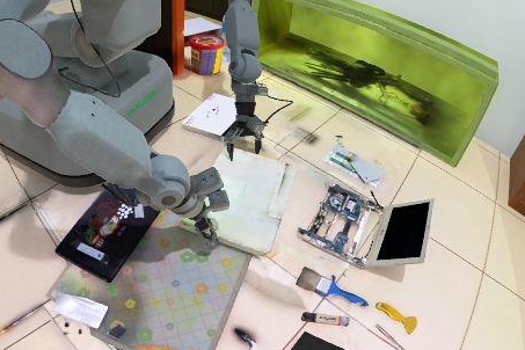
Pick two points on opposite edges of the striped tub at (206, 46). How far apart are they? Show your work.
Real size ≈ 14.5 cm
Edge pixels: (191, 55), (221, 55)
Apparent size = 221 − 191 = 30 px
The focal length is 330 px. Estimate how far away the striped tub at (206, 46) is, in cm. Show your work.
Distance = focal length × real size / apparent size = 330 × 14.5 / 30 = 159.5 cm
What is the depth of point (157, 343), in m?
0.615
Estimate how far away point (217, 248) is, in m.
0.825
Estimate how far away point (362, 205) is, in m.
0.954
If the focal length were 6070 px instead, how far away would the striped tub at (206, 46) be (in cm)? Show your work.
Distance = focal length × real size / apparent size = 6070 × 14.5 / 30 = 2933.8 cm
